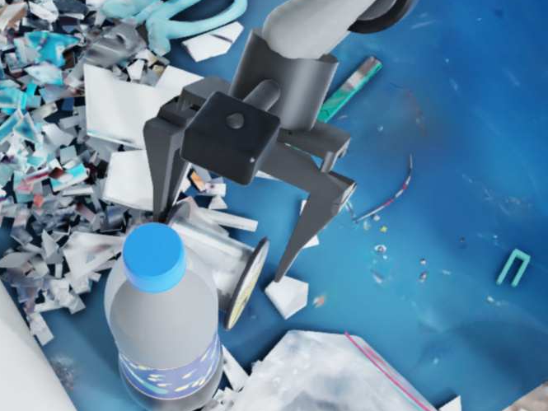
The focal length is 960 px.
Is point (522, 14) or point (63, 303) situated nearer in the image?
point (63, 303)

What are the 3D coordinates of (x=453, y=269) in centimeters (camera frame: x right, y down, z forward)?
(12.9, 4.6, 68.9)

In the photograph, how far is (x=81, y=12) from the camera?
72.8cm

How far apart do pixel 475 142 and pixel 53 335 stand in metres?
0.343

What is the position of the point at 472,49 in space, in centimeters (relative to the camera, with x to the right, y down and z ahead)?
(15.9, -12.4, 76.6)

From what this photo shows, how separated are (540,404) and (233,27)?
364 millimetres

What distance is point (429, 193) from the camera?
713 mm

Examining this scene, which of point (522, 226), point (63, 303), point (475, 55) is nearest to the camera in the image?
point (63, 303)

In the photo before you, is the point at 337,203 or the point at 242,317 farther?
the point at 242,317

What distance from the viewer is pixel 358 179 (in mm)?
714

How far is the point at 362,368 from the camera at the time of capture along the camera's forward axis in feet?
2.114

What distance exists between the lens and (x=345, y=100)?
28.89 inches

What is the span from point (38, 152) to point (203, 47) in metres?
0.155

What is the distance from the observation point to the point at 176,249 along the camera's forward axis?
435 mm

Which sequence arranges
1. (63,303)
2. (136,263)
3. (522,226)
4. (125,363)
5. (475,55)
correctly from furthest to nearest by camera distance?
(475,55) > (522,226) > (63,303) > (125,363) > (136,263)

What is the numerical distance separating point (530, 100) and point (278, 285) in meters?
0.254

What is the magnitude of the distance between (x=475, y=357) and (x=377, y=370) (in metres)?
0.072

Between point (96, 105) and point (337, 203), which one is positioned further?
point (96, 105)

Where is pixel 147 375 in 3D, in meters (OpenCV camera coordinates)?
(-0.071, 0.094, 0.533)

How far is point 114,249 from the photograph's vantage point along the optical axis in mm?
667

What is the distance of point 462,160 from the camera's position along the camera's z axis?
2.380 ft

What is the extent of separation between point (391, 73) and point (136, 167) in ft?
0.715

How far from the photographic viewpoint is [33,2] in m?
0.751
